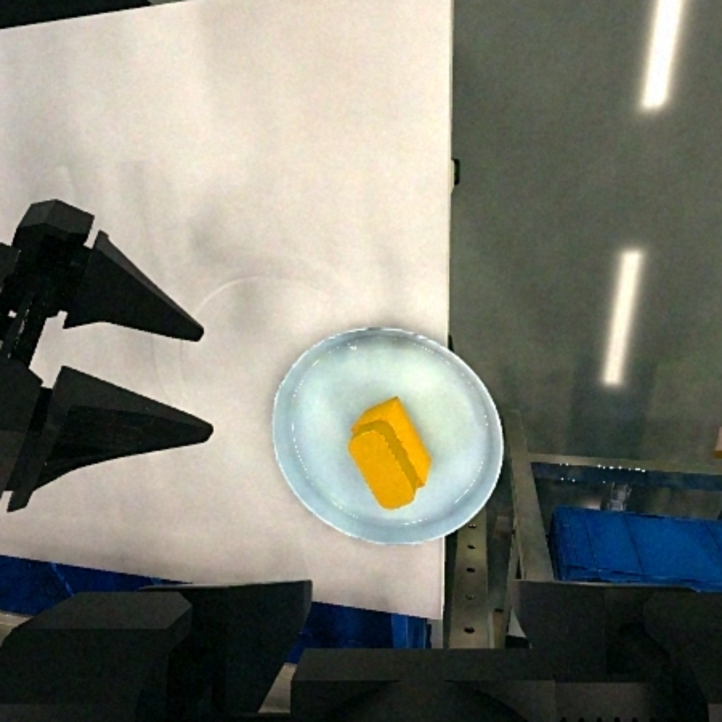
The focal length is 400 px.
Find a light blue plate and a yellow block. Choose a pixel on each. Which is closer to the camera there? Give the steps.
Light blue plate: pixel (437, 393), depth ≈ 30.8 cm
Yellow block: pixel (393, 435), depth ≈ 27.7 cm
Comparison: 27.7 < 30.8
Answer: yellow block
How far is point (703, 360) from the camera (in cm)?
96.3
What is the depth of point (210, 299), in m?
0.326
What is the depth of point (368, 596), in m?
0.389
